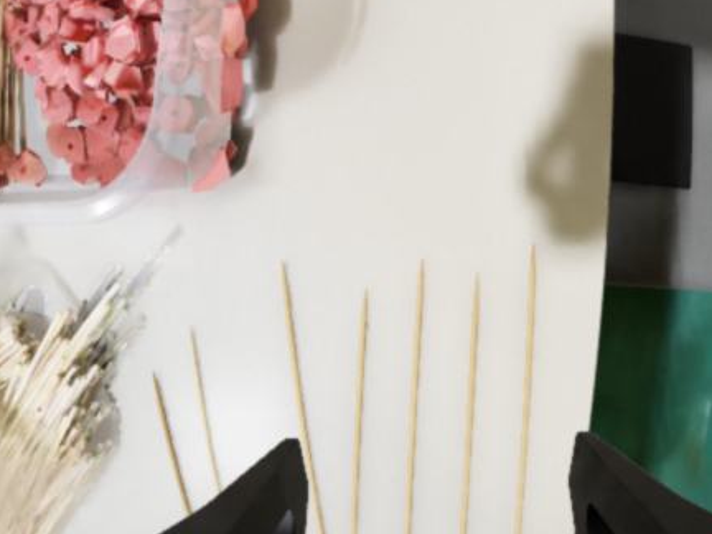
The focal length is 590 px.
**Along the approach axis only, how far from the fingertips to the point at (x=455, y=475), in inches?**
4.1 inches

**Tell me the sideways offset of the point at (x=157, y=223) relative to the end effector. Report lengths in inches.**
Left 4.6 inches

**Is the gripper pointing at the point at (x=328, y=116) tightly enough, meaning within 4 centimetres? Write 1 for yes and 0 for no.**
0

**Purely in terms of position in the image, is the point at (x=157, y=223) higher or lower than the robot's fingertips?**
Higher

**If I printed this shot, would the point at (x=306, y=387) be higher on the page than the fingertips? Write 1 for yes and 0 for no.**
1

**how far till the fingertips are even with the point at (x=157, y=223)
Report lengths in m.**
0.140 metres

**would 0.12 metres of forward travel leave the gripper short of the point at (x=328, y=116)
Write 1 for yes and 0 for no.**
1

